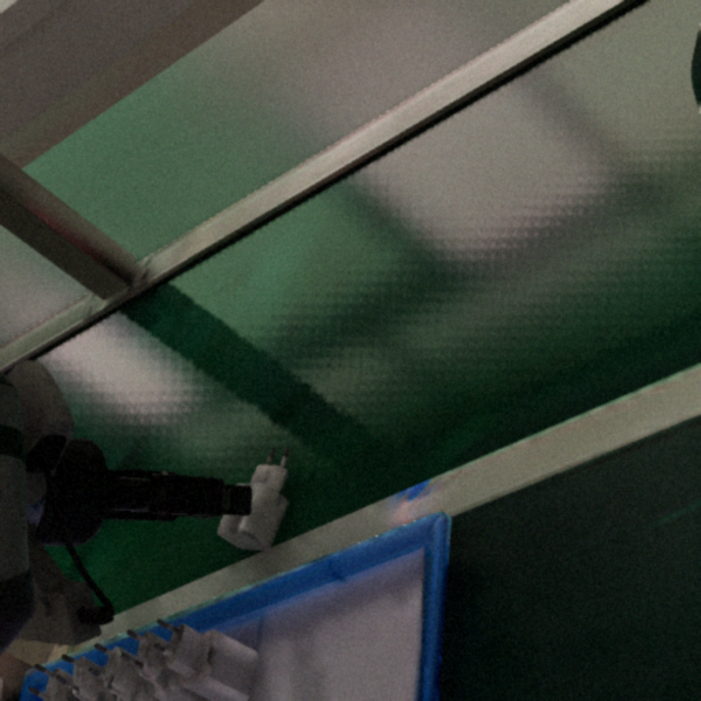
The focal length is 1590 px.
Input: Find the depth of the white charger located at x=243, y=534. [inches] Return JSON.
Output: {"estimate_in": 46.4}
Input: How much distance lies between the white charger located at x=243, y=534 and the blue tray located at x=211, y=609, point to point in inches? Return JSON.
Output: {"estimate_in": 2.4}
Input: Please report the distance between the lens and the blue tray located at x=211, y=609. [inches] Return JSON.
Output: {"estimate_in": 45.3}
